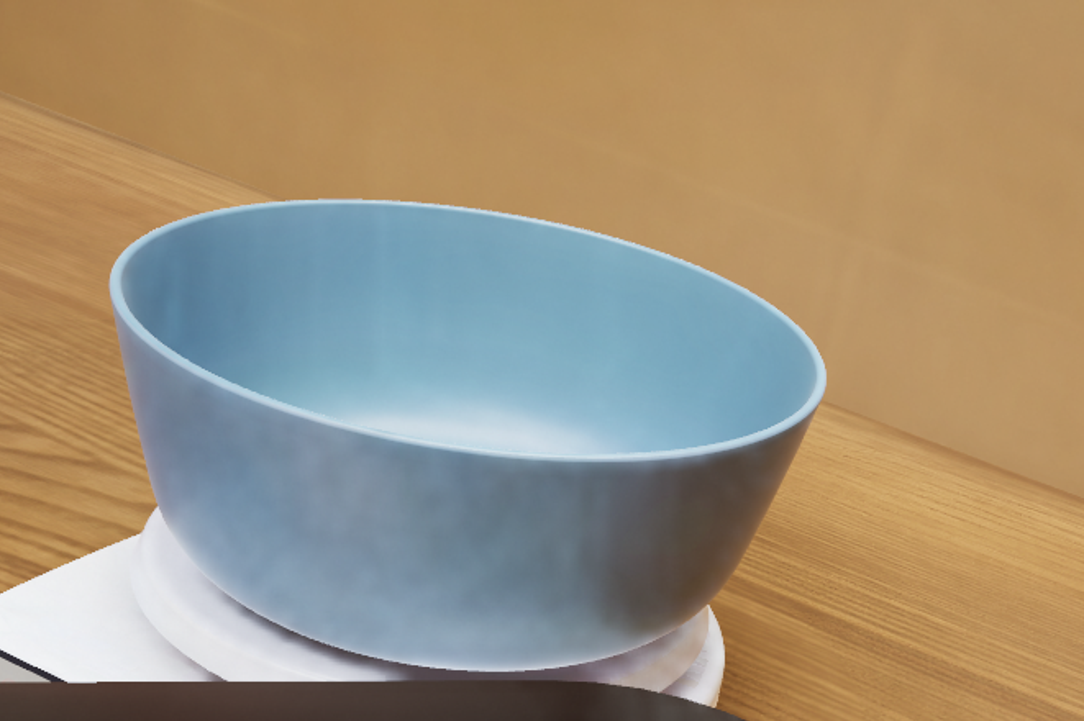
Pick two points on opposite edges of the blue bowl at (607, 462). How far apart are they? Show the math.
True size ≈ 14.1 cm
Edge pixels: (129, 391), (780, 484)
Apparent size = √((780 - 129)² + (484 - 391)²) = 658 px
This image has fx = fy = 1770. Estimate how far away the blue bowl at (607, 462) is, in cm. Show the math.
Depth = focal length · true size / apparent size = 1770 · 14.1 / 658 = 37.9 cm
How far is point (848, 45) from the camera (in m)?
0.671
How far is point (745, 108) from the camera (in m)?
0.699
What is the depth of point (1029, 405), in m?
0.676
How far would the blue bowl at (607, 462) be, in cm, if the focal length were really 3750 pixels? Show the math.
Depth = focal length · true size / apparent size = 3750 · 14.1 / 658 = 80.4 cm
